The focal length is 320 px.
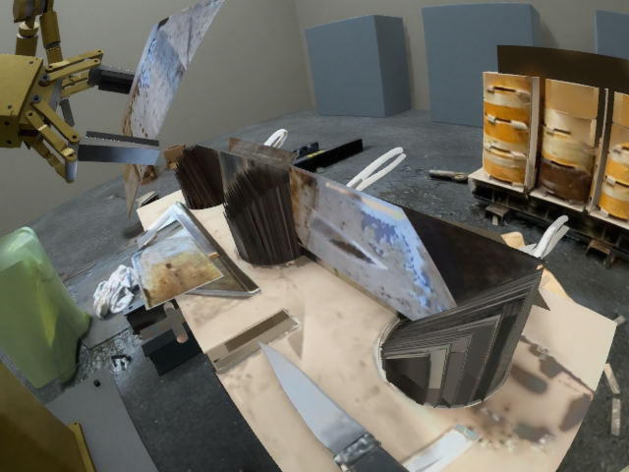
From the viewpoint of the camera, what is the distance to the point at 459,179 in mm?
1281

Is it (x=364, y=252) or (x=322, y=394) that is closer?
(x=322, y=394)

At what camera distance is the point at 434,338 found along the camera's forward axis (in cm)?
15.2

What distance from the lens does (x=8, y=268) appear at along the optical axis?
51.5cm

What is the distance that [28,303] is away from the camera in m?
0.562

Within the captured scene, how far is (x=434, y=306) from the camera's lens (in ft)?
0.622

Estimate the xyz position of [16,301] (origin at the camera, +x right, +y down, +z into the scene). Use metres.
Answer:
(-0.724, 0.159, 0.535)

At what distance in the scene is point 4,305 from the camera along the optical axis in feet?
1.674

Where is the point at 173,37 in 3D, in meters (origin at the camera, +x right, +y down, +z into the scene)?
(-0.109, -0.153, 0.201)

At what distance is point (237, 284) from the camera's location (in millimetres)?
286

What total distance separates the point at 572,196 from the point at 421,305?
90.7 cm

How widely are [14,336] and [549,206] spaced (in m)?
1.574

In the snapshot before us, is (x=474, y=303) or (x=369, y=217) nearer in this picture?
(x=474, y=303)

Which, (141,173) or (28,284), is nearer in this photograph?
(141,173)

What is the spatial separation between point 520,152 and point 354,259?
925mm

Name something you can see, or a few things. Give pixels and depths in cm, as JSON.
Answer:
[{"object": "green container", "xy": [32, 308], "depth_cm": 57.2}, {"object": "rusty metal sheet", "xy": [142, 119], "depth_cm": 26.3}, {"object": "knife", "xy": [364, 447], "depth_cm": 13.9}, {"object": "white rag", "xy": [123, 284], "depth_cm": 92.1}]

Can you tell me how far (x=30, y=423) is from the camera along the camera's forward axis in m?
0.323

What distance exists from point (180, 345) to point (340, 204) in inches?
25.44
